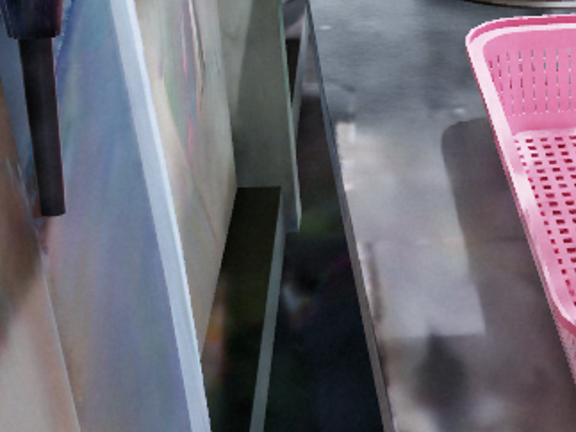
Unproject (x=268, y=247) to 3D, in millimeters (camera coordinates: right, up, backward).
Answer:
(-20, -33, -1203)

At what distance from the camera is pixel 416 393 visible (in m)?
0.387

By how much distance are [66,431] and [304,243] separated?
2.300ft

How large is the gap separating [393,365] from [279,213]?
870mm

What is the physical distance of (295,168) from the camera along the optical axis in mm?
1317

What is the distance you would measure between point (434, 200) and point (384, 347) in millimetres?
101

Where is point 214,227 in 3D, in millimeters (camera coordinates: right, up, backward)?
(-73, -12, -1150)

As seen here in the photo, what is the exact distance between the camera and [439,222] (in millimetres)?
475

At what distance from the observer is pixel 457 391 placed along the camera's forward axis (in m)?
0.386

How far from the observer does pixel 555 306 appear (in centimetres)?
33.7

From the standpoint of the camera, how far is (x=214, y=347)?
107.1cm

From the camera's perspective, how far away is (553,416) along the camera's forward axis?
14.64 inches

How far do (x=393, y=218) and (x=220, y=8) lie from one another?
0.754 meters

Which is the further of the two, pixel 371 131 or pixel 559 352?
pixel 371 131

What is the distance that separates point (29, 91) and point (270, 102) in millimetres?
893

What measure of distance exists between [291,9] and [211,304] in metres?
0.747

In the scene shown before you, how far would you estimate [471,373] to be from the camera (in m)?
0.393

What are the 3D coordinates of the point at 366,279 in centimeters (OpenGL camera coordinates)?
(3.1, -2.5, -44.5)

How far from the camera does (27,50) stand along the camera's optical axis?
356 mm
